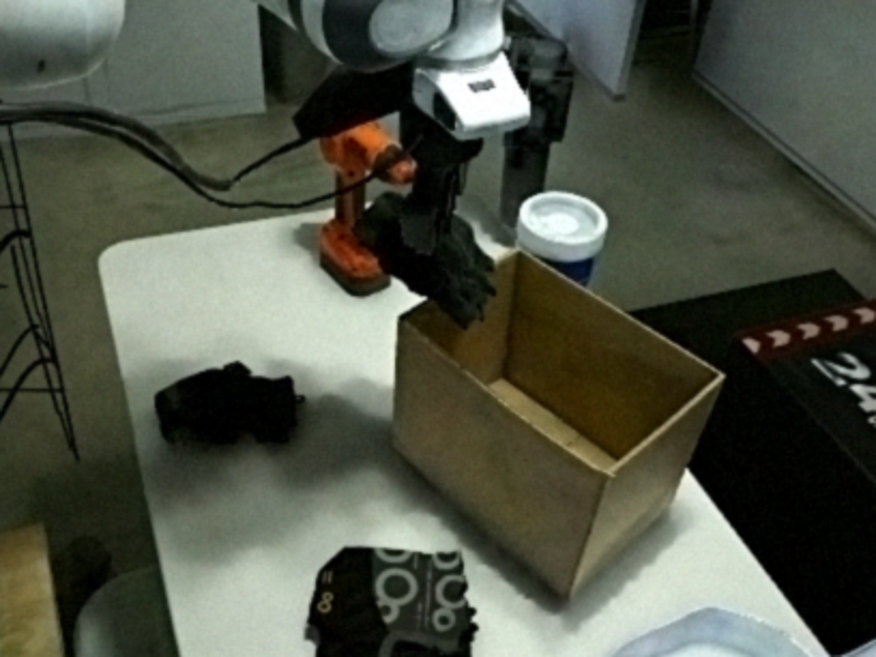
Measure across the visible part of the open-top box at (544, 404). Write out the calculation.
Actual size ≈ 35.2 cm
Endpoints: (421, 302), (667, 506)
Size in the image = √((667 − 421)² + (506 − 302)²) = 320 px
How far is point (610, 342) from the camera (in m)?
0.985
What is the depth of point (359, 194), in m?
1.208
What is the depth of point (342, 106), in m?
0.714
